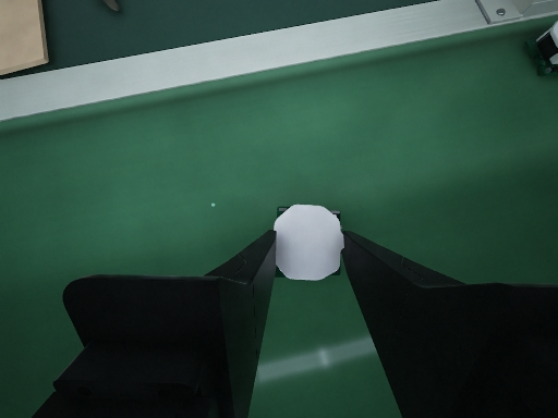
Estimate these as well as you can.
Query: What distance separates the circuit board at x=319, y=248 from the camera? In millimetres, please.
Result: 103 mm
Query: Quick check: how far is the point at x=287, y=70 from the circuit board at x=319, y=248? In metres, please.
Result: 0.167 m
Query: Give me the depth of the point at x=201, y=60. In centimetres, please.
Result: 18.6 cm
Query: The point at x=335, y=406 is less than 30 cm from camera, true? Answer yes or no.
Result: Yes
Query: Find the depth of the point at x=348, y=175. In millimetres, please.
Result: 166 mm
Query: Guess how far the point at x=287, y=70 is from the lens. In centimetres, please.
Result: 18.7 cm
